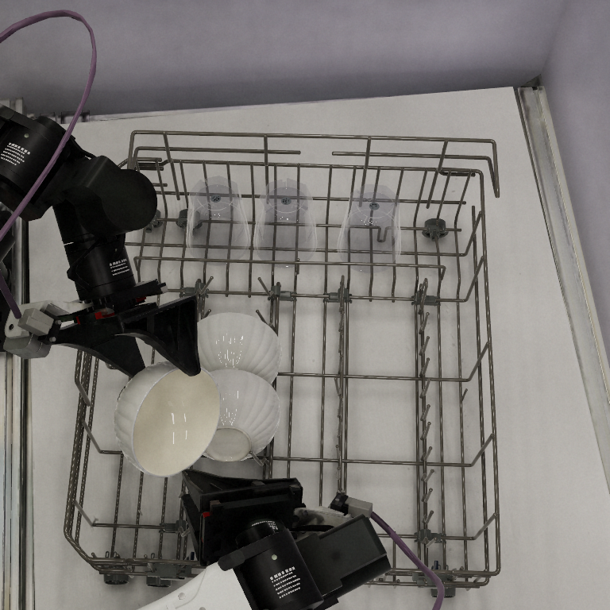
The white bowl at x=175, y=438 and the grey wire dish rack at x=424, y=534 sit about 32cm from each other.
Along the camera's viewing axis, the surface at x=65, y=496 is 130cm out.
The distance between the lens and the surface at x=137, y=530 is 125cm.
In camera coordinates, the grey wire dish rack at x=424, y=534 has a depth of 124cm.
A straight line from the surface at x=481, y=20 to the clear glass at x=277, y=228 would be 43cm long.
From the lens, the white bowl at x=175, y=438 is about 113cm away.
The clear glass at x=277, y=228 appears at a camera distance of 132cm.
